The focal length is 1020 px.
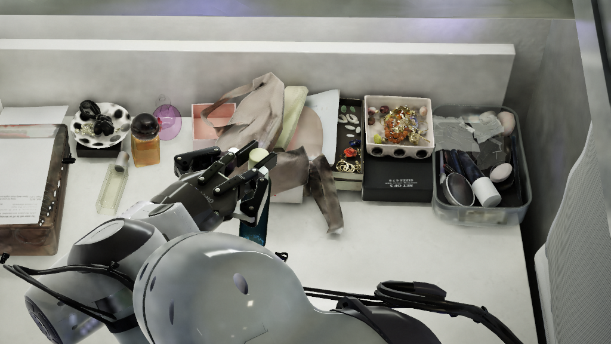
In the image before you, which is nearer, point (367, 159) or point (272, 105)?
point (272, 105)

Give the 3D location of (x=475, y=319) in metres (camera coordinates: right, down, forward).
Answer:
(0.123, 0.107, 0.741)

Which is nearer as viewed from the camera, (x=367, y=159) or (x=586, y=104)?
(x=586, y=104)

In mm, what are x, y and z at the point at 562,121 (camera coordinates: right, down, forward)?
(367, -72, 1451)

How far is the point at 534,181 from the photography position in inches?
63.94

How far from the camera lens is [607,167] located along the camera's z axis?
94.4cm

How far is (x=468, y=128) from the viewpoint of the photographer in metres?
1.68

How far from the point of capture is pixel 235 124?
1537 millimetres

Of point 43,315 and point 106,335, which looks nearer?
point 43,315

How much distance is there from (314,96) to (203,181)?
488 millimetres

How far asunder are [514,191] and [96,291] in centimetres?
81.0

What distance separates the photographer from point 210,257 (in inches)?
28.68

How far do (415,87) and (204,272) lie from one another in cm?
99.7

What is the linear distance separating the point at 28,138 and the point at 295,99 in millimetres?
417

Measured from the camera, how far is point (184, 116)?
1706 mm

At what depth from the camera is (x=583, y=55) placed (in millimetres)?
1060

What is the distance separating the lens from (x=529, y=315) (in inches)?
58.11

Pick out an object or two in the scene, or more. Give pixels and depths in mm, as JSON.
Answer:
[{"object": "translucent plastic bin", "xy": [507, 214], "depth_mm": 1553}, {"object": "dark brown box", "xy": [40, 239], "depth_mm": 1486}]
